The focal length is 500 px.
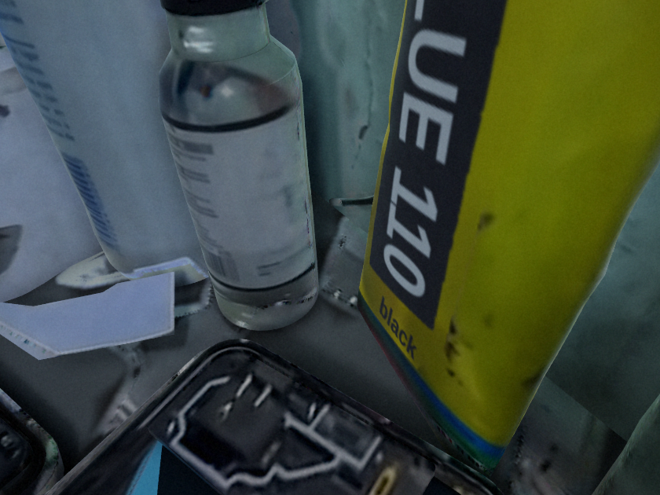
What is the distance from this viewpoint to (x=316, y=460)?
10.4 cm

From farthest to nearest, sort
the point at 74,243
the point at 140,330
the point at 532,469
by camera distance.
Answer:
1. the point at 74,243
2. the point at 140,330
3. the point at 532,469

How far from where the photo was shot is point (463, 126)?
0.069 meters

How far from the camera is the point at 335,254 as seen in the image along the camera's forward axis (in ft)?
0.590

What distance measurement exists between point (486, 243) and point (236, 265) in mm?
78

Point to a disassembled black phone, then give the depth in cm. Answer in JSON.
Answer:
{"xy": [320, 489], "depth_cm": 10.0}

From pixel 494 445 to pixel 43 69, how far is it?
0.130 m

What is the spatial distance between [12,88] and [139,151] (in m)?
0.063

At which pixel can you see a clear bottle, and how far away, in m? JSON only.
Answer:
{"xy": [239, 220], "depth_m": 0.125}

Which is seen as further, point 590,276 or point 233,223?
point 233,223

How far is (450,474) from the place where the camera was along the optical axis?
0.103 metres

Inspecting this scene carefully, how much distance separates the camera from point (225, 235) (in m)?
0.129

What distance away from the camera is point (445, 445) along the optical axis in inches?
4.34

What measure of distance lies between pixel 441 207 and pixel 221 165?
55 millimetres

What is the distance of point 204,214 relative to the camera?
126 millimetres

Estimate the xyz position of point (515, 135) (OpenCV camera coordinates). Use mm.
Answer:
(23, -14, 63)

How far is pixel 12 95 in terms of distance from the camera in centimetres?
16.3

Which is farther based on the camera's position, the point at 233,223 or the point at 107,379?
the point at 107,379

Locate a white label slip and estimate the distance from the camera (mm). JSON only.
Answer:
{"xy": [41, 330], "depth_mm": 145}

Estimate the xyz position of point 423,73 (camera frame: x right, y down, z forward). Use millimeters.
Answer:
(14, -26, 75)
